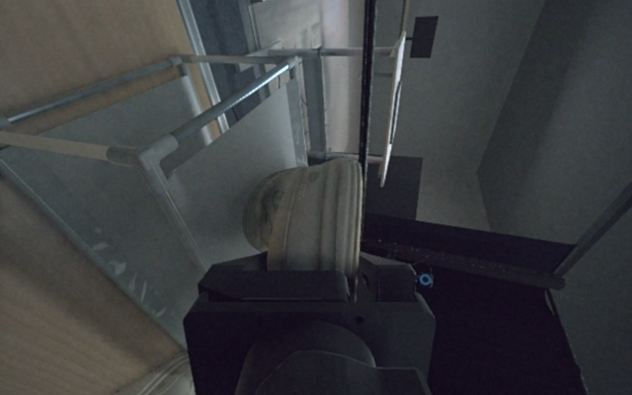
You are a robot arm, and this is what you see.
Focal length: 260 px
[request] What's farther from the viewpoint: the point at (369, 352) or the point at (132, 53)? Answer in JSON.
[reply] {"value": "point at (132, 53)"}
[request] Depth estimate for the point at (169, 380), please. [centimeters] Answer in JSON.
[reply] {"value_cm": 44.3}
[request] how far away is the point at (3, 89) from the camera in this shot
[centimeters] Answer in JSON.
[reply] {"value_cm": 23.6}
